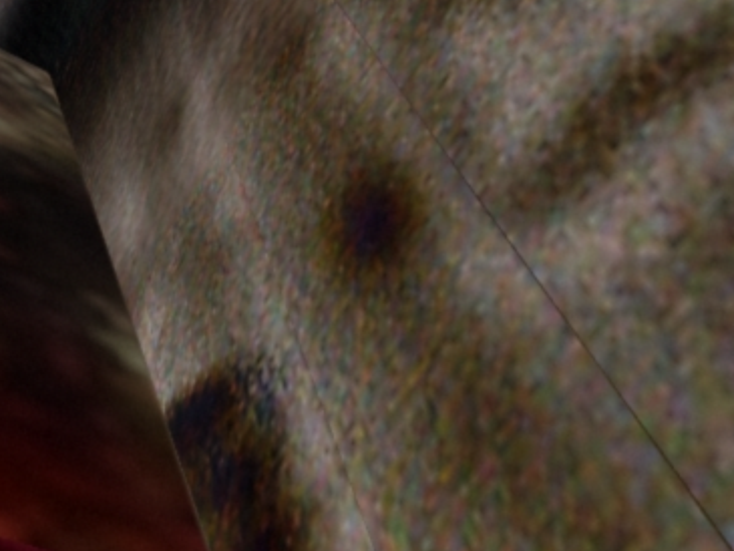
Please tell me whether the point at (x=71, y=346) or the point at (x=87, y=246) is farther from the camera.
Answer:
The point at (x=87, y=246)
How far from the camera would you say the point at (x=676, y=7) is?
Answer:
203 mm
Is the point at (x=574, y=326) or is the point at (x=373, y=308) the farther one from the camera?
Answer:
The point at (x=373, y=308)
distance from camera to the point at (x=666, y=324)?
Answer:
173 mm
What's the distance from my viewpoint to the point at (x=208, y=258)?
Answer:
335 mm
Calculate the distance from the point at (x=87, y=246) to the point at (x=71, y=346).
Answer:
23 mm
